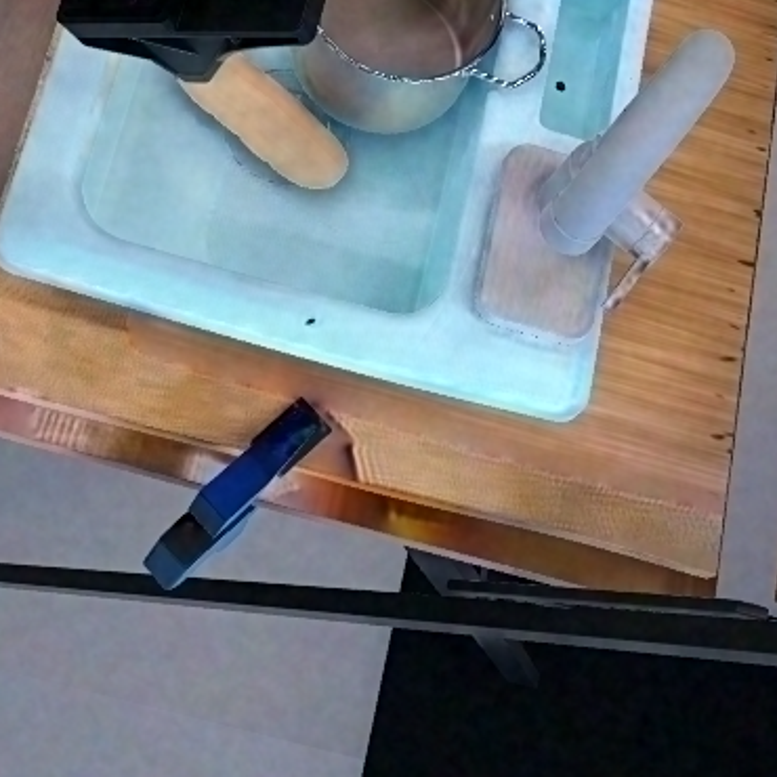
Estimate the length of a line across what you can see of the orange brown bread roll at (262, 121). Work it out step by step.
True span: about 3.1 cm
Endpoints: (245, 142), (287, 92)
Span in pixels = sqrt((287 - 245)^2 + (142 - 92)^2) = 65 px
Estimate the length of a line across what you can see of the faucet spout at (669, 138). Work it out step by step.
True span: about 8.1 cm
Endpoints: (571, 256), (732, 65)
Span in pixels = sqrt((732 - 571)^2 + (256 - 65)^2) = 250 px
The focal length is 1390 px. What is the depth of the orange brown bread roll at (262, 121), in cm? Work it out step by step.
Distance = focal length * true span / span in pixels = 1390 * 3.1 / 65 = 66.3 cm
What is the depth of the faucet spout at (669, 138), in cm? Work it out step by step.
Distance = focal length * true span / span in pixels = 1390 * 8.1 / 250 = 45.0 cm
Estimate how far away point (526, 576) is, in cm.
67.4
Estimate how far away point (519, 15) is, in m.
0.654
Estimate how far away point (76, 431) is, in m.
0.648
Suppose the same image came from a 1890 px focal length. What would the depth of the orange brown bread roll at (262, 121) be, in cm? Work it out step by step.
Distance = focal length * true span / span in pixels = 1890 * 3.1 / 65 = 90.1 cm
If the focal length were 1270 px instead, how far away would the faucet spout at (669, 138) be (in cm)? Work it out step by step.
Distance = focal length * true span / span in pixels = 1270 * 8.1 / 250 = 41.1 cm
